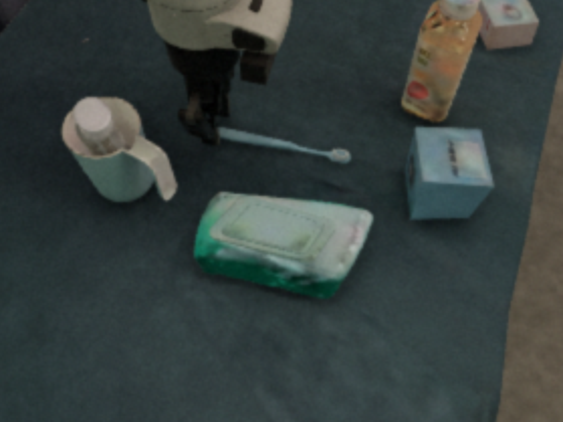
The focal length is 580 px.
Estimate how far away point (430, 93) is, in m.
0.71
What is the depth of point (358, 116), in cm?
75.5
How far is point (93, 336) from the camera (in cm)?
60.7
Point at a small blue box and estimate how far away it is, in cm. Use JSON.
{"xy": [438, 166], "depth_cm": 62.5}
